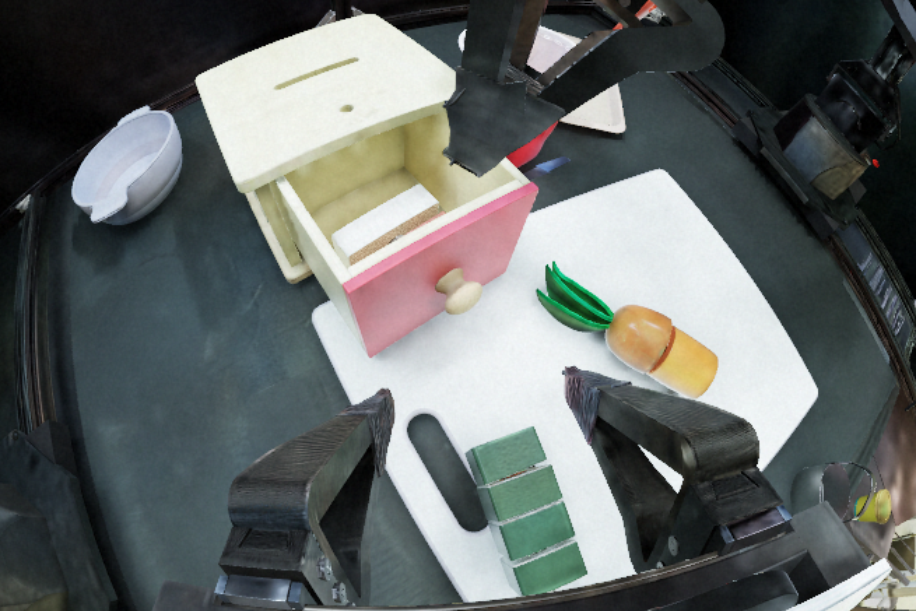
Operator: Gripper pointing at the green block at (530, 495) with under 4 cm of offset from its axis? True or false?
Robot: false
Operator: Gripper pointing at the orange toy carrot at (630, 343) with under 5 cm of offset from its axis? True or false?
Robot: false
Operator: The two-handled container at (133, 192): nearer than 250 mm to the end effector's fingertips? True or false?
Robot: false
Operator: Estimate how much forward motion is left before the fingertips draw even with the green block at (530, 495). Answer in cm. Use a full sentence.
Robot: Depth-wise, along the approach, the green block at (530, 495) lies in front of the fingers by 0.7 cm.
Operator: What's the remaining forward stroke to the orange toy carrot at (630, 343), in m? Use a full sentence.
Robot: Along where the gripper points, the separation between its tips and the orange toy carrot at (630, 343) is 0.080 m.
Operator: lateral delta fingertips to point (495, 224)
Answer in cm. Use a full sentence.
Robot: The left-right offset of point (495, 224) with respect to the end effector is 1.7 cm right.
